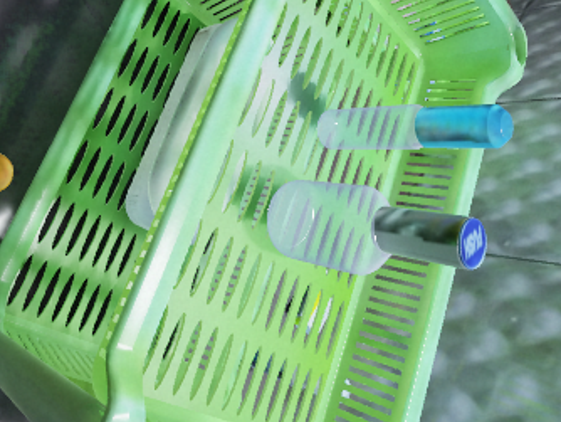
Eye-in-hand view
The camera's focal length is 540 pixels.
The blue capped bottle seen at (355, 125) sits 282 mm from the camera.
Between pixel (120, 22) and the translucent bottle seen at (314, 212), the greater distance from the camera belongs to pixel (120, 22).
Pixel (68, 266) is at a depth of 341 mm.
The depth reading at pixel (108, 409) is 161 mm.
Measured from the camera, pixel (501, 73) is 350 mm away.
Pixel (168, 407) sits 242 mm from the camera.
